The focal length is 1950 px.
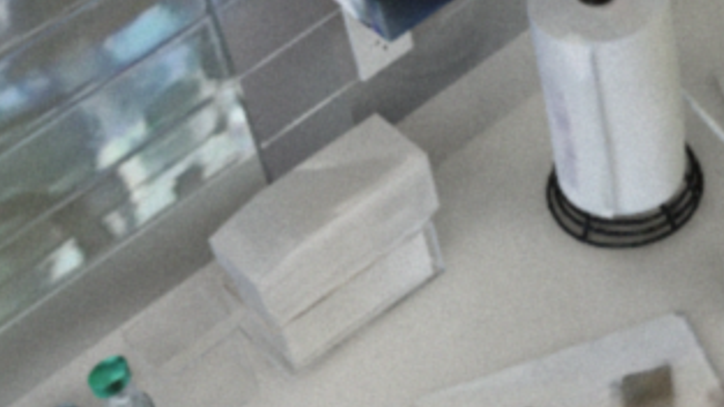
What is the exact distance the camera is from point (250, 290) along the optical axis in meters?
2.025

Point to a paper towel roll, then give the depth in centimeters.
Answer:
(588,65), 193.0 centimeters

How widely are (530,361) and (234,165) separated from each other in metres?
0.377

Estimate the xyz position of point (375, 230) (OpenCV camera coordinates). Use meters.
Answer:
(0.015, 0.028, 2.062)

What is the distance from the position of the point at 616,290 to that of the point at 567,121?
0.213m

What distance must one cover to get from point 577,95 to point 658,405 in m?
0.330

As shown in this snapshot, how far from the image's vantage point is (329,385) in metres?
2.106

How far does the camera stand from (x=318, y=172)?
205.3cm

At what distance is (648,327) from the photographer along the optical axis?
2073 mm

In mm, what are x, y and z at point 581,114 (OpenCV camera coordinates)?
(224, -91, 1993)

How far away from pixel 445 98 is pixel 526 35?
123 mm

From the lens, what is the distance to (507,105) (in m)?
2.294

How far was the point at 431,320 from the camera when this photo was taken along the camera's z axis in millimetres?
2136

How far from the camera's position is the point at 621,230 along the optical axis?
7.107ft

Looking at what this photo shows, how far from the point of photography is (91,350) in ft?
6.807
